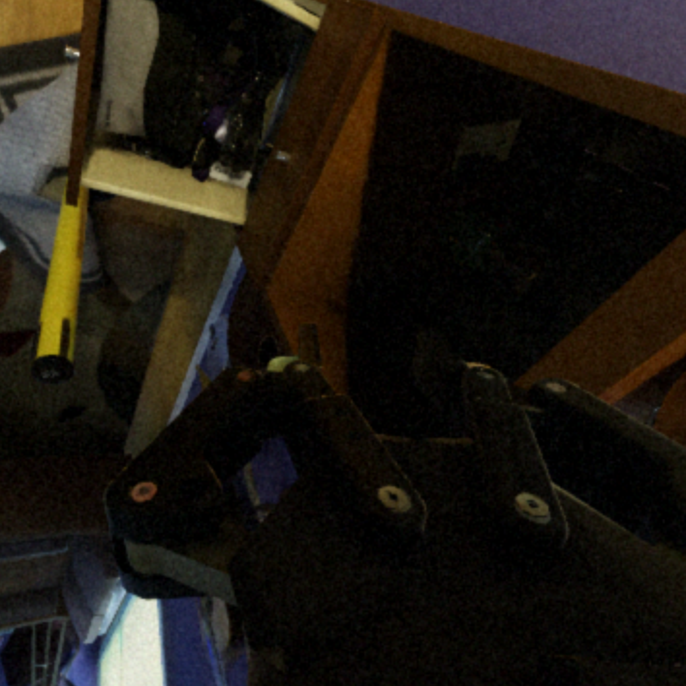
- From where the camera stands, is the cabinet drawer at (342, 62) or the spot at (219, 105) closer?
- It looks like the cabinet drawer at (342, 62) is nearer.
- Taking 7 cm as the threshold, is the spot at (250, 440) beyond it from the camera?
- yes
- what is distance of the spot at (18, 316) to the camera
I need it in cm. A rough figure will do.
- 149 cm.
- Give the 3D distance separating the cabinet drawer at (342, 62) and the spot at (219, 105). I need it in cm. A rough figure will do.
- Straight line: 29 cm.
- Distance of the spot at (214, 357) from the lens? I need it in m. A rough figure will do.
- Its depth is about 1.56 m.
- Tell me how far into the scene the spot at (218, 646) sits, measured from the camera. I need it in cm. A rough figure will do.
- The camera is 113 cm from the spot at (218, 646).
